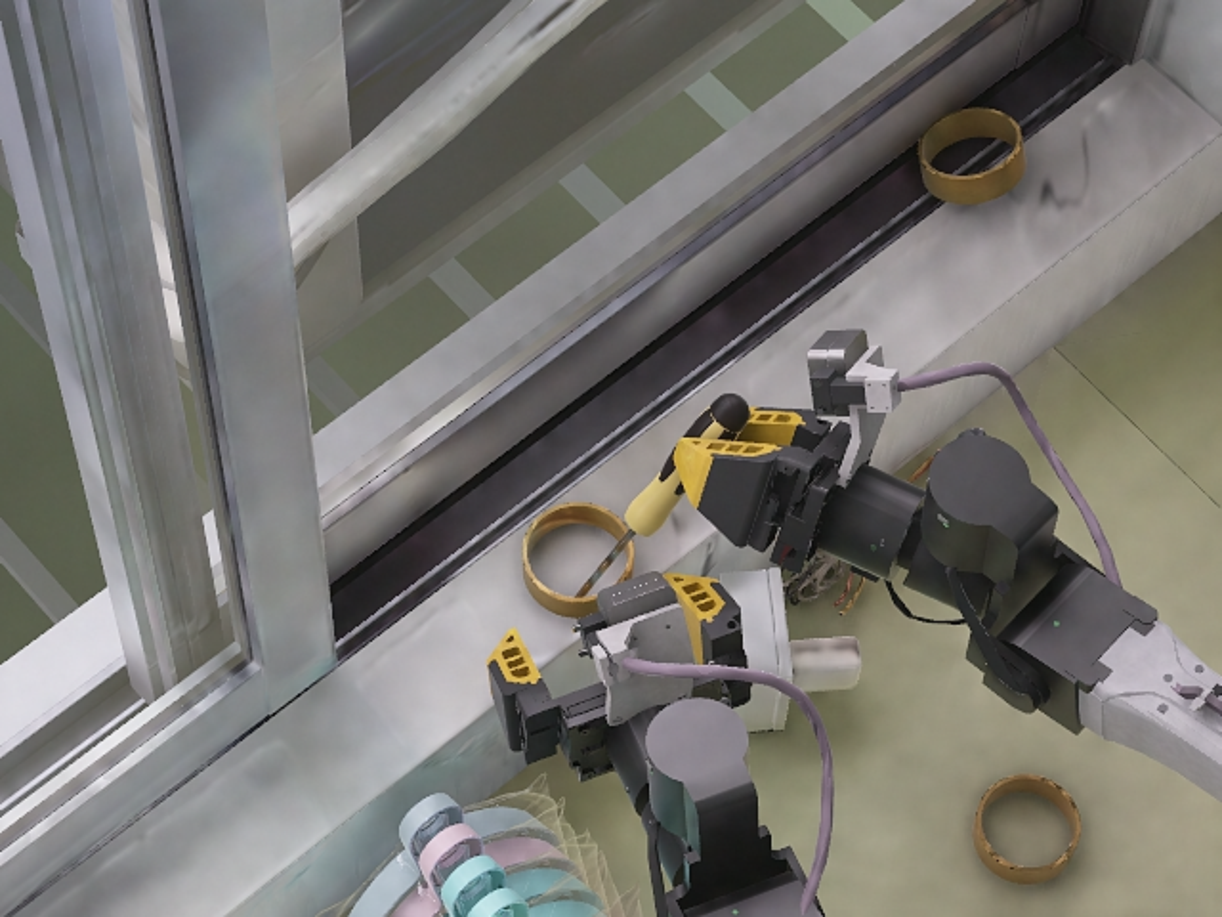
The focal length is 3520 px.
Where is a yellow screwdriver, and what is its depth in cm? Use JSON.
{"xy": [659, 503], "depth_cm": 207.9}
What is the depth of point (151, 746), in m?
2.027
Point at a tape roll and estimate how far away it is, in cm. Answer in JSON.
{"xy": [547, 597], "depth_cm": 213.1}
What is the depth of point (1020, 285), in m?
2.260
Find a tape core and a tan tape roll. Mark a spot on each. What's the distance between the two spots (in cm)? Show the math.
Tape core: at (982, 843), depth: about 220.3 cm
Tan tape roll: at (957, 130), depth: about 232.0 cm
Gap in the image plane: about 45.7 cm
Depth gap = 232.0 - 220.3 = 11.7 cm
Straight-line distance = sqrt(gap in the image plane^2 + depth gap^2) = sqrt(45.7^2 + 11.7^2) = 47.2 cm
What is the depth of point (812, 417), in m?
2.067
